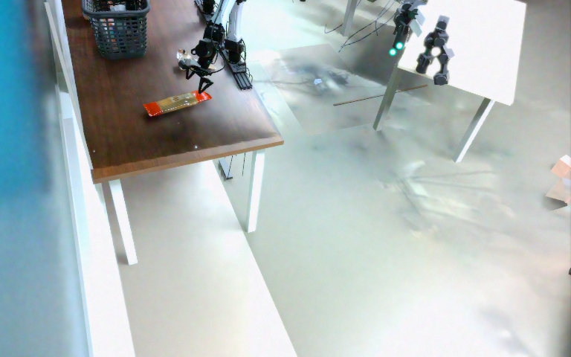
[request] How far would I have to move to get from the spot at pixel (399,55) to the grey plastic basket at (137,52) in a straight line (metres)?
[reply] About 1.57 m.
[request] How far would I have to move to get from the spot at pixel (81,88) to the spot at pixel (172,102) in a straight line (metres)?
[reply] About 0.44 m.
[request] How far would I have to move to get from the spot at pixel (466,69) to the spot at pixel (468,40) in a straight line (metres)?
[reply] About 0.35 m.
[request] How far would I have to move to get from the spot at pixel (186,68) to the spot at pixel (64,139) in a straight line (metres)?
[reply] About 0.77 m.
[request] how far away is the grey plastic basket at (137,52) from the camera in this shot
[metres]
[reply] About 2.31 m.
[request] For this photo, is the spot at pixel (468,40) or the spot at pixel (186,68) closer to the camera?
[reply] The spot at pixel (186,68).
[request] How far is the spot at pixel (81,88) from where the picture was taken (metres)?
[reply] About 2.14 m.
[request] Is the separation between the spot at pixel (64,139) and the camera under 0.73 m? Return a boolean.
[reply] False
